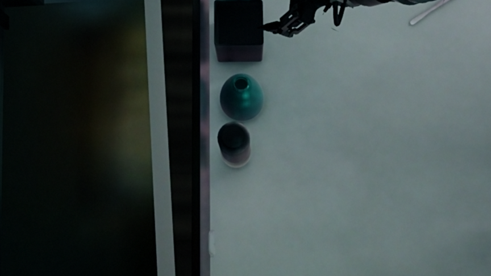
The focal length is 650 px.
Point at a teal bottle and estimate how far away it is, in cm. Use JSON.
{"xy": [242, 100], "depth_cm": 111.7}
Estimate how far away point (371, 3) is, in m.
0.907
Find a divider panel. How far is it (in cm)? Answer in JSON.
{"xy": [203, 90], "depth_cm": 103.7}
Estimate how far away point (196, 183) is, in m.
0.939
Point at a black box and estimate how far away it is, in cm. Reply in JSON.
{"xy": [231, 20], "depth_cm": 125.8}
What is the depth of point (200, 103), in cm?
98.2
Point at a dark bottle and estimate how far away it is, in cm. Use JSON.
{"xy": [232, 136], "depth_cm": 100.9}
